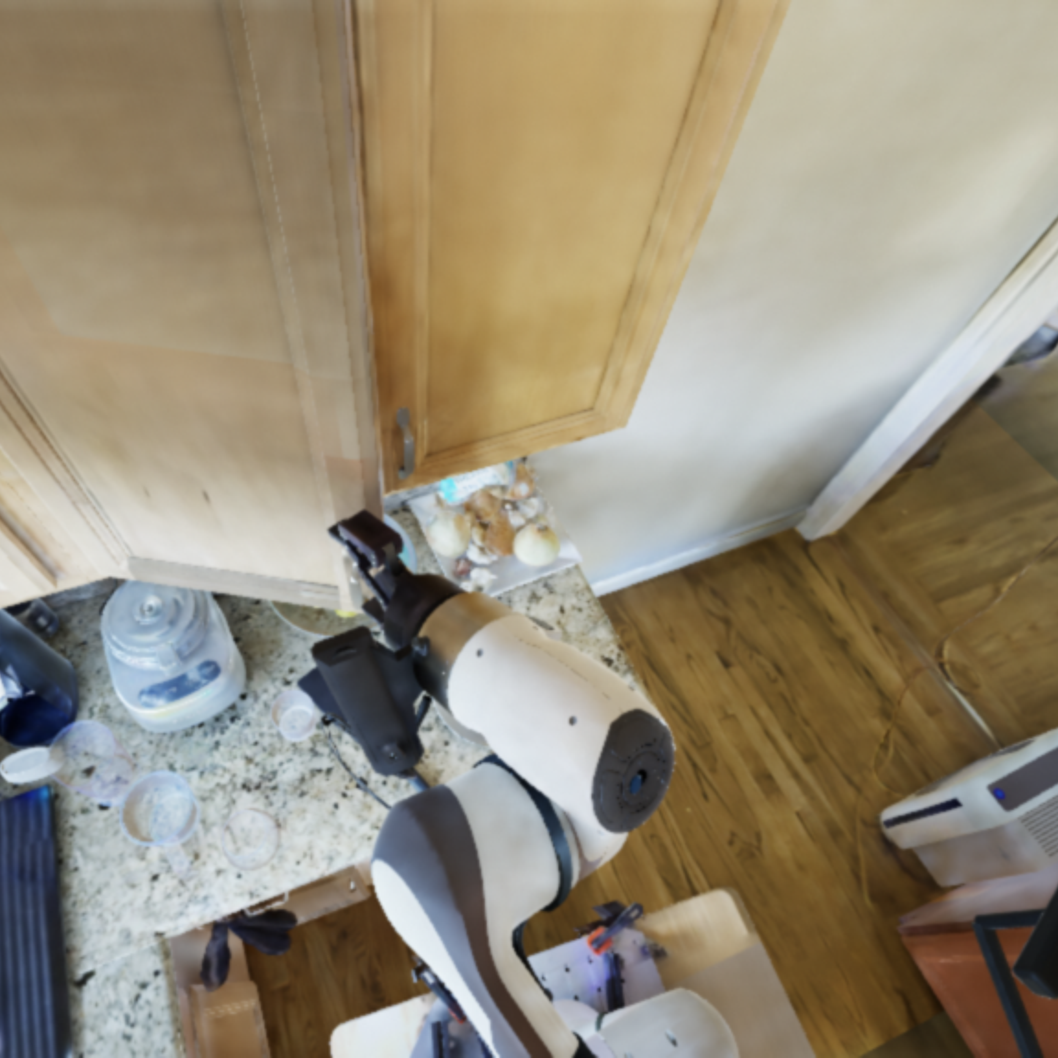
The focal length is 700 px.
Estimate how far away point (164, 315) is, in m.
0.471
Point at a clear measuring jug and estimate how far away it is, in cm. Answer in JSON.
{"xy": [157, 798], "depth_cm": 115.5}
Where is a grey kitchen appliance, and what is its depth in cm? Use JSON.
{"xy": [169, 627], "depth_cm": 116.9}
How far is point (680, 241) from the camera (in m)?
0.723
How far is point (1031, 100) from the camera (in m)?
1.220
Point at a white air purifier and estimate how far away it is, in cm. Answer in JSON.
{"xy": [985, 832], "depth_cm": 172.8}
